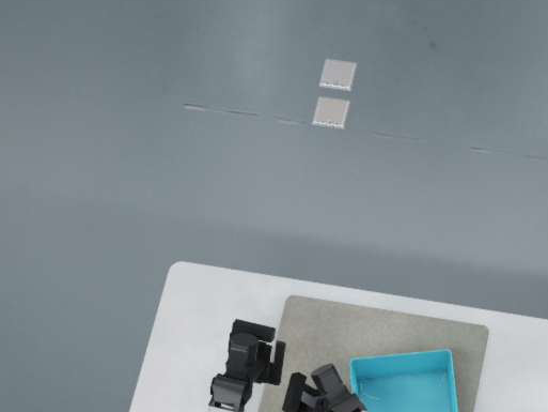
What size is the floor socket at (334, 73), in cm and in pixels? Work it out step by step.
True size: about 10.1 cm
Edge pixels: (321, 72), (354, 76)
Size in pixels = sqrt((354 - 321)^2 + (76 - 72)^2) = 33 px
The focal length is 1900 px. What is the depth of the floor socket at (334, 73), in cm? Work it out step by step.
Depth = focal length * true size / size in pixels = 1900 * 10.1 / 33 = 581.5 cm
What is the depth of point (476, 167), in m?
5.52
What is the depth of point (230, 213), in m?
5.51
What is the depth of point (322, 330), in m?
4.53
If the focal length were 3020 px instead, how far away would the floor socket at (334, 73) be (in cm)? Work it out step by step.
Depth = focal length * true size / size in pixels = 3020 * 10.1 / 33 = 924.3 cm
